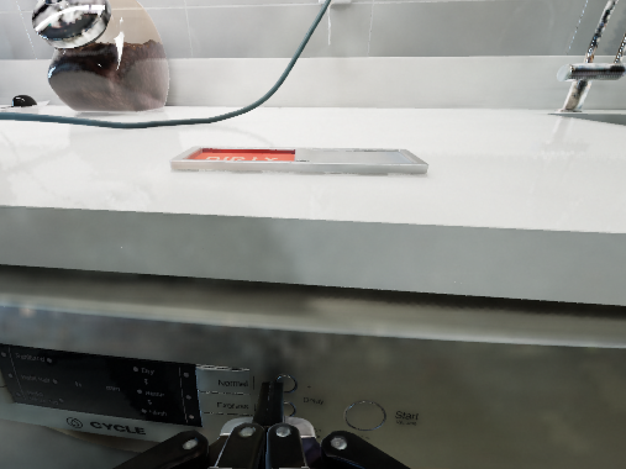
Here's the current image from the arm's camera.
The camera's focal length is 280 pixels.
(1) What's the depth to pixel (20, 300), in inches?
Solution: It's 5.5 in away.
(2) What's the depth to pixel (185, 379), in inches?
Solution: It's 5.9 in away.
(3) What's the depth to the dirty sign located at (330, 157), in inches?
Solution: It's 8.0 in away.
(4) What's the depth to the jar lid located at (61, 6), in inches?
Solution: It's 14.9 in away.
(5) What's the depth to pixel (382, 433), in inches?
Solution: It's 6.4 in away.
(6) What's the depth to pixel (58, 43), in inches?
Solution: It's 15.1 in away.
